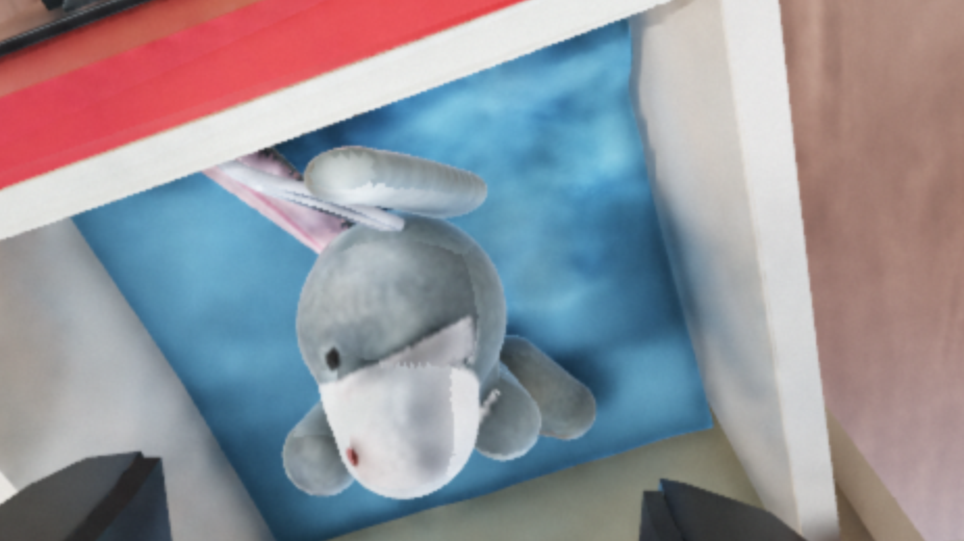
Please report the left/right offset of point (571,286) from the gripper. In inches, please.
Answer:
Best guess: 1.2 inches to the right.
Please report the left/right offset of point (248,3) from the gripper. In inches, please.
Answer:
Best guess: 0.6 inches to the left.
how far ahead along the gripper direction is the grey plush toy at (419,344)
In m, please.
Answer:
0.023 meters forward.
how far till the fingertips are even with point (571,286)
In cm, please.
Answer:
Still 6.7 centimeters.
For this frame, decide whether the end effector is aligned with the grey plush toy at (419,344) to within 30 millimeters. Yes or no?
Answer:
Yes
